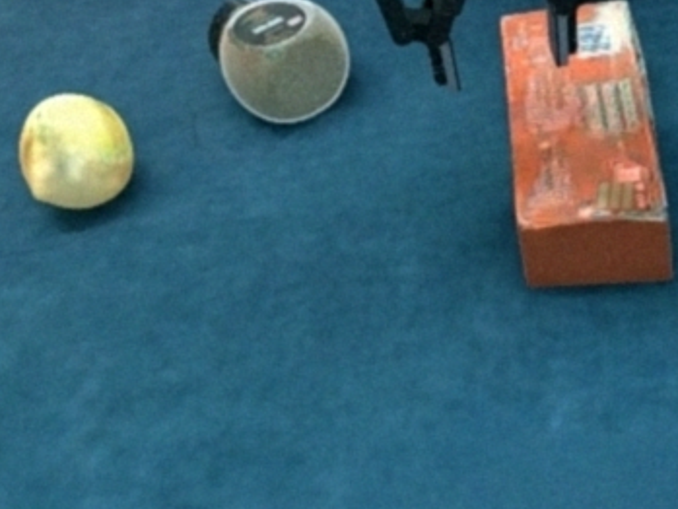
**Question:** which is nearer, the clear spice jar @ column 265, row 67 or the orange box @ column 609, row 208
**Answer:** orange box

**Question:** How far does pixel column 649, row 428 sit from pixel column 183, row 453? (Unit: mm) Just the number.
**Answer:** 257

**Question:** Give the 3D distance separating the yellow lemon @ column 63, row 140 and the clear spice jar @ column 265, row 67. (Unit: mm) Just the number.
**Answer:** 143

